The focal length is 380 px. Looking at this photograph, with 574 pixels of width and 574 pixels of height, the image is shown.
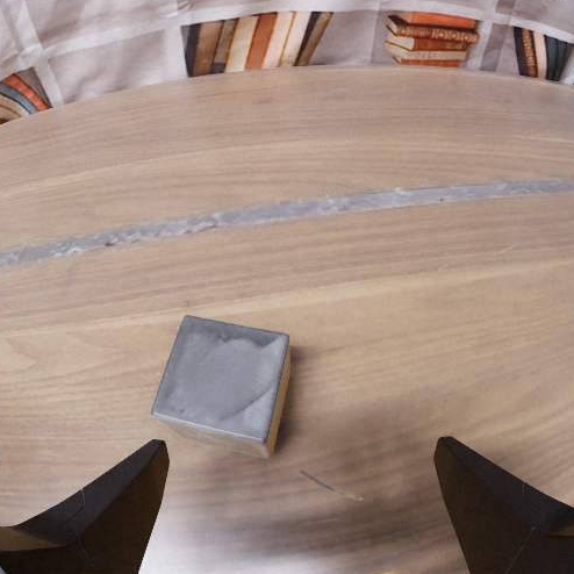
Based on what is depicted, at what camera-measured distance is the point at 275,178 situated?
31.6 cm

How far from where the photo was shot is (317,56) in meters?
0.430

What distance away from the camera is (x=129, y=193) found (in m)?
0.311

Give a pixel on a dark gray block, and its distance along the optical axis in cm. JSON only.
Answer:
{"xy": [246, 390], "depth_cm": 16.4}

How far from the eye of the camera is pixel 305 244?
27.7 cm

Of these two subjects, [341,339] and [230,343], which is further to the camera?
[341,339]

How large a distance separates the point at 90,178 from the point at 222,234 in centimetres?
16.1

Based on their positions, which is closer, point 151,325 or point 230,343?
point 230,343

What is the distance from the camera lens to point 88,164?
13.30 inches

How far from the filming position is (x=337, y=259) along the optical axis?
269 mm

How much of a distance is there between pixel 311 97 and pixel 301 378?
0.318 metres

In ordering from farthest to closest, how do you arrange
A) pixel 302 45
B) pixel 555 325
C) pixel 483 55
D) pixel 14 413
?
pixel 483 55 > pixel 302 45 > pixel 555 325 > pixel 14 413

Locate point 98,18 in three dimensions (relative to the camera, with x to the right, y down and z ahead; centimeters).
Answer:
(-22.5, -31.4, 33.4)

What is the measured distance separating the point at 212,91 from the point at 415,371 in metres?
0.377

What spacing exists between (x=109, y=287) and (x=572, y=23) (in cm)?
74.0

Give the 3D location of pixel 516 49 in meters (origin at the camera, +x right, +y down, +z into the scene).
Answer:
(0.369, -0.377, 0.452)

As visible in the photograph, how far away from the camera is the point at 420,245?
27.5cm

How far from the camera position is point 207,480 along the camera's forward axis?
18.9cm
